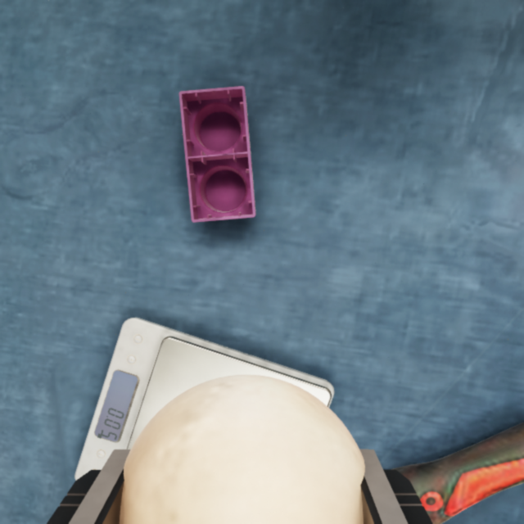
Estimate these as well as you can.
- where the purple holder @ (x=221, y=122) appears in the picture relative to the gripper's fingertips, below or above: Above.
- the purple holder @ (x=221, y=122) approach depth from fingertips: 0.16 meters.
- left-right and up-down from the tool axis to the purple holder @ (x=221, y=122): Left by 0.02 meters / up by 0.12 meters.
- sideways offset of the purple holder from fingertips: Left by 0.02 meters.
